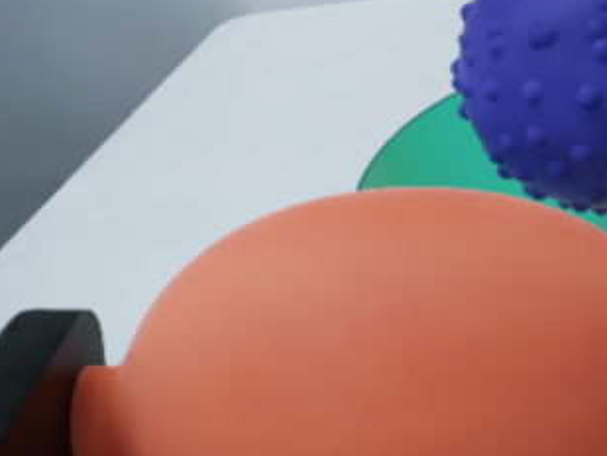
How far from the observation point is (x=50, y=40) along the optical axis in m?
0.75

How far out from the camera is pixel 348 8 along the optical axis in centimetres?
62.0

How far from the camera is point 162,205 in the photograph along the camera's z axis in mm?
437

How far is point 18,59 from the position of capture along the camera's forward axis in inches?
30.49

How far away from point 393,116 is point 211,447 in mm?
402

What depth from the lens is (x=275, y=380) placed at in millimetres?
62

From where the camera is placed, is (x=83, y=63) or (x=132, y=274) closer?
(x=132, y=274)

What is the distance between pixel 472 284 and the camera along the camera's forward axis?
0.06 m

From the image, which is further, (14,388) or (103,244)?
(103,244)

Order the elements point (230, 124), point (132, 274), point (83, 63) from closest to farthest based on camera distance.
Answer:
1. point (132, 274)
2. point (230, 124)
3. point (83, 63)

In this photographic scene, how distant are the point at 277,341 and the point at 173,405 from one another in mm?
10

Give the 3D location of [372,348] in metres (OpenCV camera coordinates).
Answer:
(0.005, 0.009, 0.061)

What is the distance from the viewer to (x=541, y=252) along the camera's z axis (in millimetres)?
64

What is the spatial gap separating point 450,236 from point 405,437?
16 millimetres

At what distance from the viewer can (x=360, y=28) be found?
0.58 m

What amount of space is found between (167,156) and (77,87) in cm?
32.5

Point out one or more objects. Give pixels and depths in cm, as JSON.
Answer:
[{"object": "orange toy", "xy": [329, 392], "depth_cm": 6.1}]

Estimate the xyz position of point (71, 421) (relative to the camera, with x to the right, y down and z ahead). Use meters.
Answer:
(-0.020, 0.016, 0.072)
